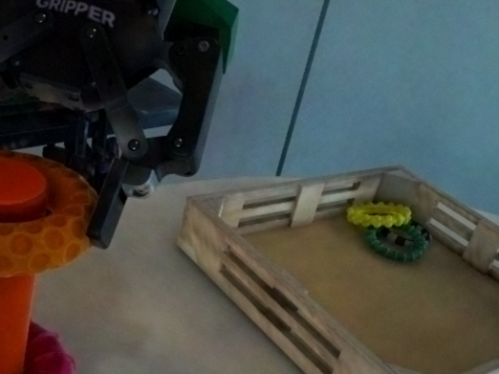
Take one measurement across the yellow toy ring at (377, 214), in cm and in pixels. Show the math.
Real size ~ 6.5 cm
Edges: (347, 214), (410, 214)
Apparent size = 410 - 347 = 63 px
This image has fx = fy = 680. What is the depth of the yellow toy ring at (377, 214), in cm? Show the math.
Distance from the camera = focal length * real size / apparent size = 680 * 6.5 / 63 = 70.2 cm
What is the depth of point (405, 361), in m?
0.563
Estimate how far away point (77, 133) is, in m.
0.799
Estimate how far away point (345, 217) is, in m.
0.762
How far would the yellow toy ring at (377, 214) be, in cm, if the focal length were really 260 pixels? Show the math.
Distance from the camera = focal length * real size / apparent size = 260 * 6.5 / 63 = 26.8 cm
